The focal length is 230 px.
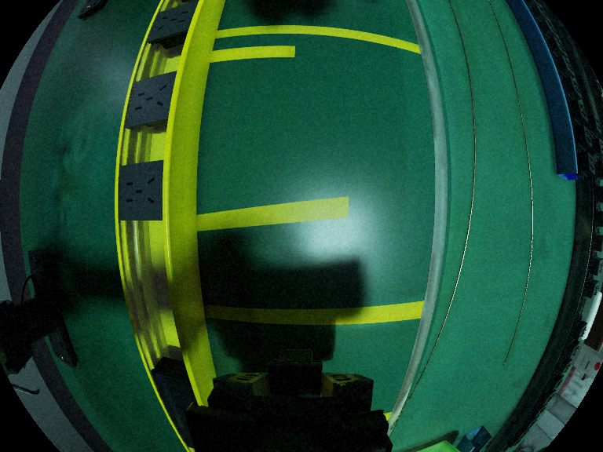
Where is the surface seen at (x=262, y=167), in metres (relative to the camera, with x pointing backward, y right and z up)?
(-0.184, -0.032, 0.049)

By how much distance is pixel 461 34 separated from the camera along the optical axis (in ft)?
0.547

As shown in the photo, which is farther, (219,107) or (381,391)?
(381,391)

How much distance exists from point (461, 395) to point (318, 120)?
0.418 metres

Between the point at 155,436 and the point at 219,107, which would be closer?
the point at 219,107

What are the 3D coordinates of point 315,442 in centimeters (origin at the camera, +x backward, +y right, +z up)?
(-6.5, 0.6, -9.2)

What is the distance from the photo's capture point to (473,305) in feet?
0.659

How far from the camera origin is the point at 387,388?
0.685 ft

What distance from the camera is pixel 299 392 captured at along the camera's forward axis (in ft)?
0.515

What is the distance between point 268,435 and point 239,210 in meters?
0.162

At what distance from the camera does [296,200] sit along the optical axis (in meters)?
0.187

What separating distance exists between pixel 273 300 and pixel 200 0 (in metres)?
0.288

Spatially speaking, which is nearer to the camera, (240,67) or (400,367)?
(240,67)

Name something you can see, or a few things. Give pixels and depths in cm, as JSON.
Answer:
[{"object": "dark square block", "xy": [148, 104], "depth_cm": 13.0}, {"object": "yellow rail track", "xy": [151, 289], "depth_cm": 18.3}]

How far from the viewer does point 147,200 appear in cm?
13.7

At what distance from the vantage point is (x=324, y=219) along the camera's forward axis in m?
0.188

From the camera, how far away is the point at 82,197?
181 mm

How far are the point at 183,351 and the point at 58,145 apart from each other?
12.85 inches
